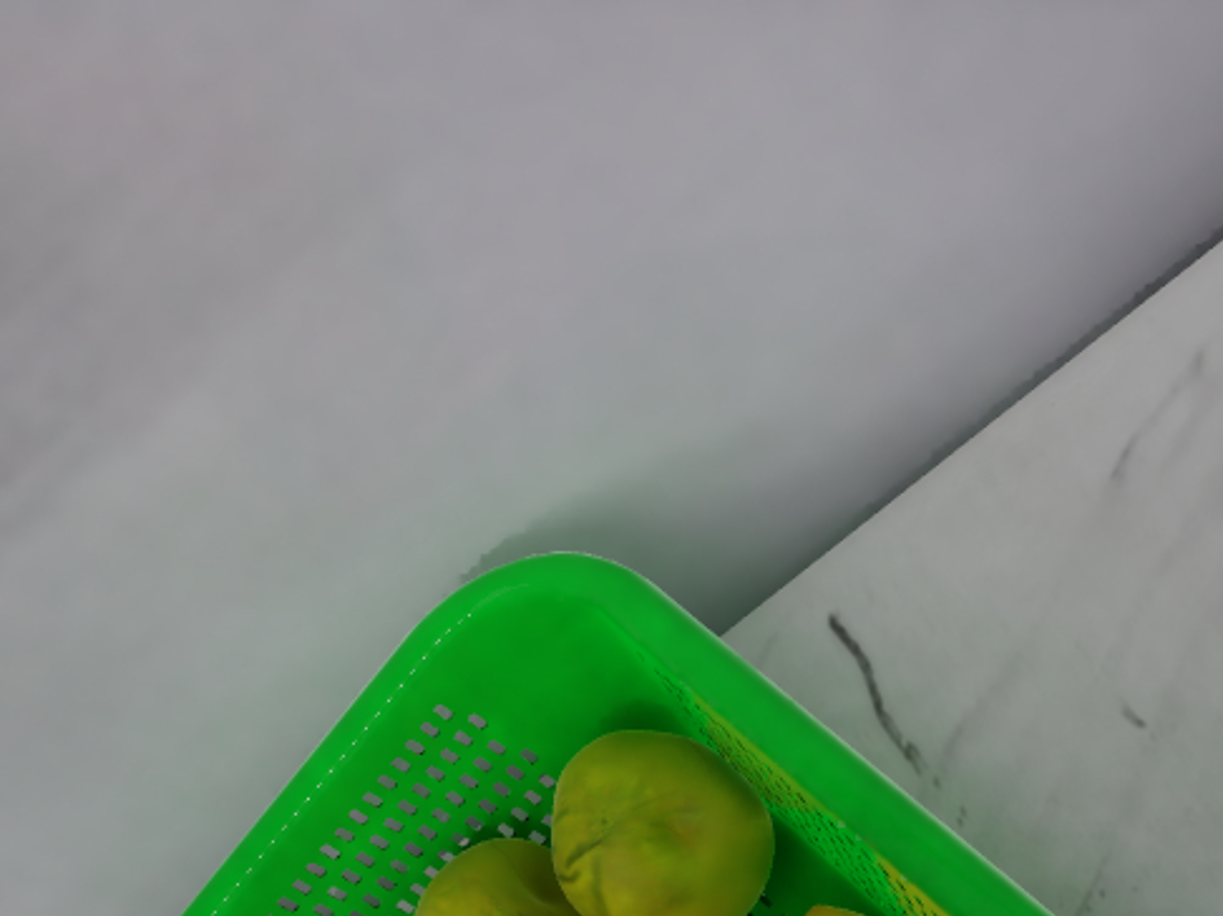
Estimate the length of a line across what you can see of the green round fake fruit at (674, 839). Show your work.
True size ≈ 7.0 cm
Endpoints: (551, 822), (774, 854)
Size in the image = √((774 − 551)² + (854 − 822)²) = 225 px
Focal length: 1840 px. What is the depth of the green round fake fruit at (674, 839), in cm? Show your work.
Distance from the camera = focal length × true size / size in the image = 1840 × 7.0 / 225 = 57.2 cm
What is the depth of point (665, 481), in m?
0.62
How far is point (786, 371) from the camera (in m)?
0.61
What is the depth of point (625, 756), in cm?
55.8
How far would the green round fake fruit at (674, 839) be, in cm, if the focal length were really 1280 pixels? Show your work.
Distance from the camera = focal length × true size / size in the image = 1280 × 7.0 / 225 = 39.8 cm
